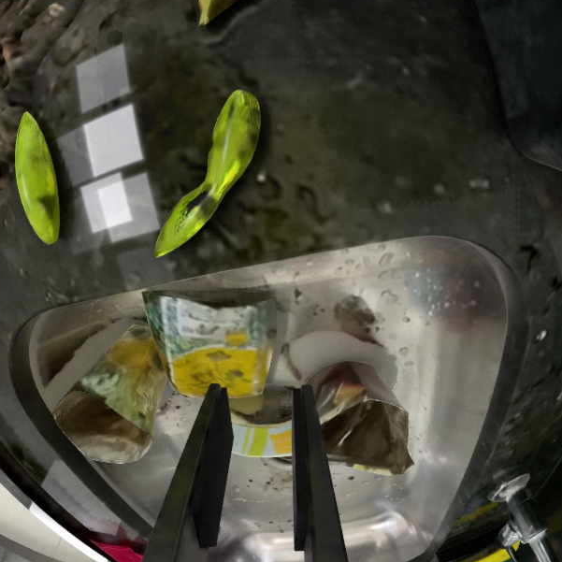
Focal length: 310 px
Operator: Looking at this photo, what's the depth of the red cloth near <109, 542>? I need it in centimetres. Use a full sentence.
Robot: The red cloth near <109, 542> has a depth from the camera of 20.6 cm.
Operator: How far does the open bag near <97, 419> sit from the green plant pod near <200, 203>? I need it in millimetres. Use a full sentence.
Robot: The 3D distance between the green plant pod near <200, 203> and the open bag near <97, 419> comes to 210 mm.
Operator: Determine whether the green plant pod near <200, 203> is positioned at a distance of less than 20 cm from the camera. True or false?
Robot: true
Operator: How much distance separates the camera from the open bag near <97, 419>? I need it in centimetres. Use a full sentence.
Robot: The open bag near <97, 419> lies at roughly 19.9 cm from the camera.
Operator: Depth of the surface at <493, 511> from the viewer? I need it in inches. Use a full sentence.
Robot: The distance between the lens and the surface at <493, 511> is 9.1 in.
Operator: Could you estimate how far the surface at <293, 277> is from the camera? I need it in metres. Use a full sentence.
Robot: The range from the camera to the surface at <293, 277> is 0.245 m.
